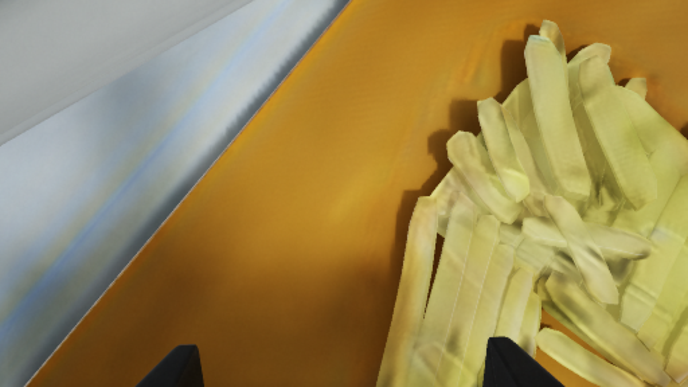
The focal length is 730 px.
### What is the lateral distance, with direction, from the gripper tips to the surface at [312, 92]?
0.6 cm left.

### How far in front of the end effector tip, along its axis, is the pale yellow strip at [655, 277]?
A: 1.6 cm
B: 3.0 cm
B

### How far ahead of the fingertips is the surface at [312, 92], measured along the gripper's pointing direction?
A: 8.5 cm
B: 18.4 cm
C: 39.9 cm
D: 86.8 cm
A

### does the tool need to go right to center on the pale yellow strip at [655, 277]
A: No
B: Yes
B

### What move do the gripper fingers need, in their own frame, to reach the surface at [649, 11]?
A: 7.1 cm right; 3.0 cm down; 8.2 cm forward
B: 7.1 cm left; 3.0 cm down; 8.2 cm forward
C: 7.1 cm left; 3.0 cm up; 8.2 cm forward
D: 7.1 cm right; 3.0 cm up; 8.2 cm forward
D

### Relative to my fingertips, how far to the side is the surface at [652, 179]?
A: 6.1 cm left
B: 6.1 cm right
B

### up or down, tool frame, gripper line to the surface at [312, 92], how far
1.0 cm up.

